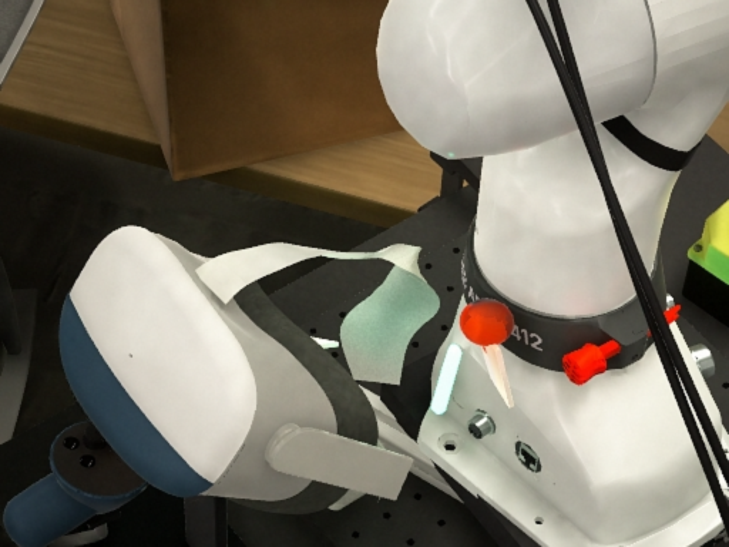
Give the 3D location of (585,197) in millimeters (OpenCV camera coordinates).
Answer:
(125, -43, 1306)

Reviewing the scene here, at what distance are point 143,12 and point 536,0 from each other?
82.7cm

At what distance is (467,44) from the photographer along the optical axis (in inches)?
46.41

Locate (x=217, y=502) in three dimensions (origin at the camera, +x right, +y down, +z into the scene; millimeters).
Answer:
(-89, 138, 1401)

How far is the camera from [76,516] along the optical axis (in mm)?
1431

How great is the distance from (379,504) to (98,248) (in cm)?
27.3

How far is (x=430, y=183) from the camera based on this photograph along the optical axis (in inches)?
77.95

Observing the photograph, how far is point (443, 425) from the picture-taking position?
147.8cm

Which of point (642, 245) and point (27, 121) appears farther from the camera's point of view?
point (27, 121)

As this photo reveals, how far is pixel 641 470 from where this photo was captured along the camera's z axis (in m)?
1.40

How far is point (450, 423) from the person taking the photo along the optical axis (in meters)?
1.48

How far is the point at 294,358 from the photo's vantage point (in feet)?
4.36

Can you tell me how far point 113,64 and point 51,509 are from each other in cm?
71.6

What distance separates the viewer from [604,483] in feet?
4.57

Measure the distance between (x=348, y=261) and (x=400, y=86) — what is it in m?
0.45

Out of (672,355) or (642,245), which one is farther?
(642,245)

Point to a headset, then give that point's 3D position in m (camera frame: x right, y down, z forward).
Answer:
(298, 433), at (-0.037, 0.089, 1.296)

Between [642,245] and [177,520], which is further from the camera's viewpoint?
[177,520]
